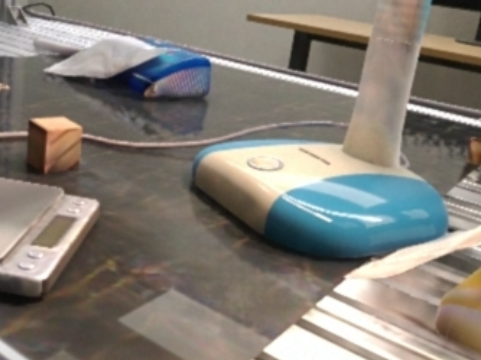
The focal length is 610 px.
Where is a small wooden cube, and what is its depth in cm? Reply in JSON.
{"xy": [45, 145], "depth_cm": 44.8}
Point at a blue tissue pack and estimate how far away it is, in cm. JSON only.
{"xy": [109, 55], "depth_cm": 77.3}
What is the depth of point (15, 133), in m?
0.52
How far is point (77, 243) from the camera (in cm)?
34.2
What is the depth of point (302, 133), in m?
0.67
